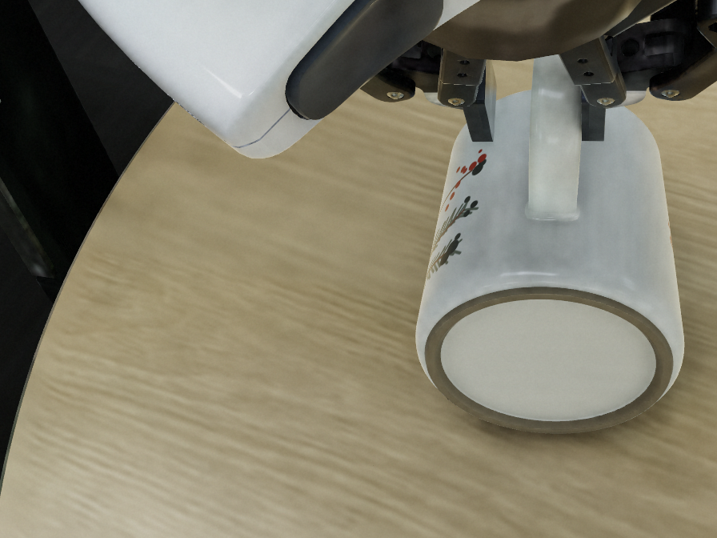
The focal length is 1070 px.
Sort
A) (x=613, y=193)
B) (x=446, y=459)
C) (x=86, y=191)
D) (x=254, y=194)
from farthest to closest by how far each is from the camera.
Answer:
(x=86, y=191), (x=254, y=194), (x=446, y=459), (x=613, y=193)

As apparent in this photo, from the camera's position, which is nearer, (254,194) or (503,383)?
(503,383)

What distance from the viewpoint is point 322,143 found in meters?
0.548

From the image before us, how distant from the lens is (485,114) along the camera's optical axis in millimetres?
343

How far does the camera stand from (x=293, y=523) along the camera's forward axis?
0.421 meters

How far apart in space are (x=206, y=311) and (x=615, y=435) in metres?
0.192

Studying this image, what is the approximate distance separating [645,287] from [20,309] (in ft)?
4.141

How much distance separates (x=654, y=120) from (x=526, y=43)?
0.312 m

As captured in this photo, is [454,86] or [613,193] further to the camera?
[613,193]

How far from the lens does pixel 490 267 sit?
36.3 centimetres

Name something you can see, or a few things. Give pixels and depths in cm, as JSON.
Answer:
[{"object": "white mug", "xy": [526, 238], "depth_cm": 36.6}]

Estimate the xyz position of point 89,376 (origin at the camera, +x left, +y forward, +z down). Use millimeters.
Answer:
(121, 482, 48)

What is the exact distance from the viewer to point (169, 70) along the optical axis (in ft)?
0.556

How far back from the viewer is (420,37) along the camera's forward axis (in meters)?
0.178

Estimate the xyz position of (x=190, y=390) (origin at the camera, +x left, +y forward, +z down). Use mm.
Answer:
(73, 468, 53)

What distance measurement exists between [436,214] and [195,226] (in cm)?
11.9

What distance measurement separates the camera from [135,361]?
0.483 meters

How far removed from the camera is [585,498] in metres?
0.407
